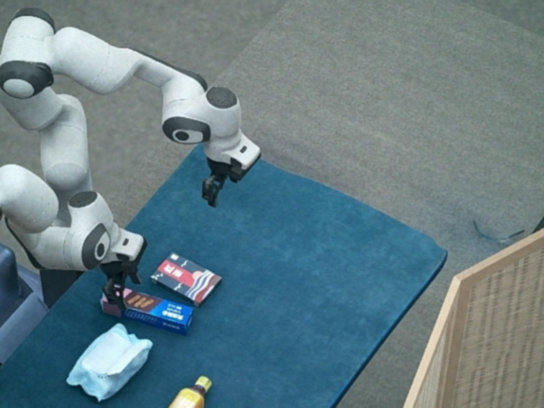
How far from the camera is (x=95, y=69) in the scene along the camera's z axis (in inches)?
158.69

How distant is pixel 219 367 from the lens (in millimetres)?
4351

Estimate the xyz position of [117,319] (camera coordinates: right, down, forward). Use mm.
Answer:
(-371, 278, 4437)

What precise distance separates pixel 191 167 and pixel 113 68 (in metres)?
0.74

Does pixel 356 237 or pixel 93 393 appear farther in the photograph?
pixel 356 237

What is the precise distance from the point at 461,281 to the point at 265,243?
52.20 inches

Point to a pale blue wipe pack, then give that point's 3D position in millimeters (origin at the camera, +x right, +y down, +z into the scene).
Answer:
[108,359], at (-380, 360, 4282)

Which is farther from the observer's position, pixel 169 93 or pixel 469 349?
pixel 169 93

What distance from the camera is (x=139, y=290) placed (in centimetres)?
449.5

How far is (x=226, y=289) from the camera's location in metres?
4.50

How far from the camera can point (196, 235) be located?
4607mm

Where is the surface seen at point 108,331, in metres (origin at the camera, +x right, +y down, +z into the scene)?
(-0.392, 0.304, 4.415)

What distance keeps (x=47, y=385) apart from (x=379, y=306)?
32.23 inches

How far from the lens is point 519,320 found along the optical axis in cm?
357.6

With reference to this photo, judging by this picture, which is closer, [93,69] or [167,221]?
[93,69]

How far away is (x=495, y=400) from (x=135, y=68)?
3.599ft

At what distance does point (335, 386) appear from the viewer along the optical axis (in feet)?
14.17

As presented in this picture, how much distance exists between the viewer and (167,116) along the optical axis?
4.17 meters
